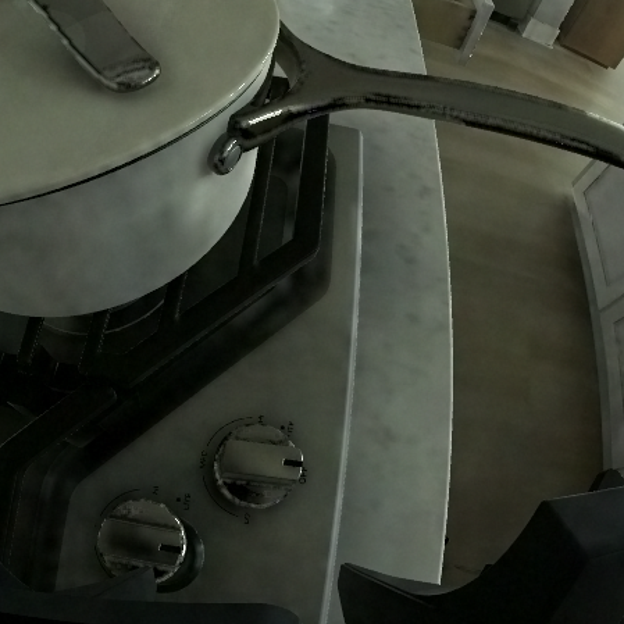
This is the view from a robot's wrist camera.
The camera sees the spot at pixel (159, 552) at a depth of 18 cm.
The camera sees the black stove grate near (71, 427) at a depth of 20 cm.
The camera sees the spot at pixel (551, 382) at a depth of 143 cm.
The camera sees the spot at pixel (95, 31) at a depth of 13 cm.
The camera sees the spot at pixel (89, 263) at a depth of 17 cm.
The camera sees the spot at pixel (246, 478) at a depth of 21 cm.
